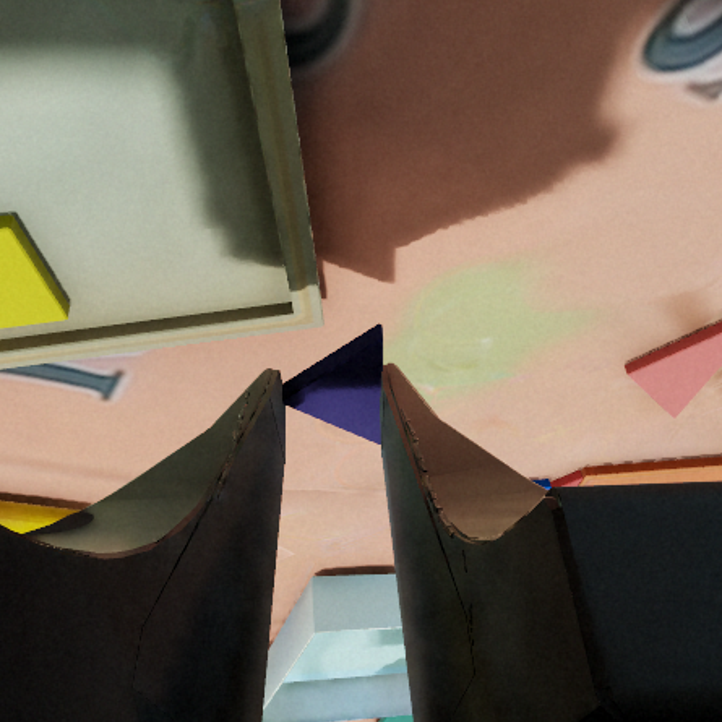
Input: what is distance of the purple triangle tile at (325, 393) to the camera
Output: 0.15 meters
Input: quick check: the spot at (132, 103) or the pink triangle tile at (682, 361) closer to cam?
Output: the spot at (132, 103)
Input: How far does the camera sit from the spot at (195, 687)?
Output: 0.08 meters
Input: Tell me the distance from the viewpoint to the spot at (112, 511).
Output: 0.08 meters
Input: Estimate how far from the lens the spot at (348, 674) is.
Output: 0.49 meters
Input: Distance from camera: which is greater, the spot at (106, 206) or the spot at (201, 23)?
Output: the spot at (106, 206)
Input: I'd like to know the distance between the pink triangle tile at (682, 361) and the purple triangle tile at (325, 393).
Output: 0.14 meters
